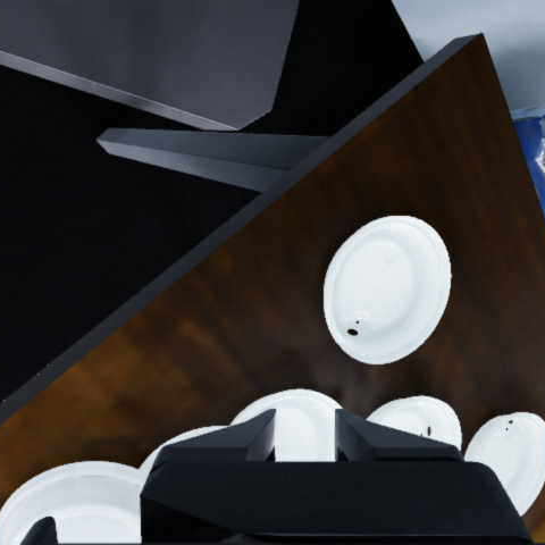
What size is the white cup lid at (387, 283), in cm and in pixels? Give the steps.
Actual span ≈ 9.1 cm
Endpoints: (387, 217), (387, 363)
Span in the image = 363 − 217 = 146 px
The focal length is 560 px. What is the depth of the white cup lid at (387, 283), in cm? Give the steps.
Distance = focal length × actual span / span in the image = 560 × 9.1 / 146 = 34.9 cm
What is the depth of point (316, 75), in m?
1.45
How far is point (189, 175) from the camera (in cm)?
135.2
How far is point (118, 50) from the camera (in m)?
1.00
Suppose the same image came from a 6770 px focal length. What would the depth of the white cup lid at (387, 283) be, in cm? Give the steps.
Distance = focal length × actual span / span in the image = 6770 × 9.1 / 146 = 422.0 cm
